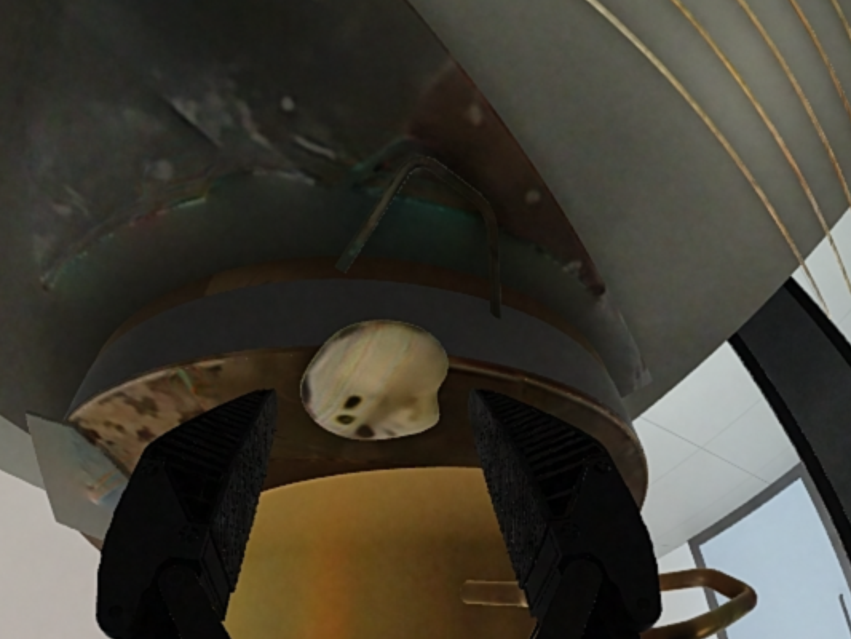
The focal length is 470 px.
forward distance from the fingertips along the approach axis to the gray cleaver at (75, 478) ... 23 millimetres
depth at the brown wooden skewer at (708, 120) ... 170 millimetres
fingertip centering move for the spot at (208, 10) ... left by 59 millimetres; up by 134 millimetres
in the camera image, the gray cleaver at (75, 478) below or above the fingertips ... below
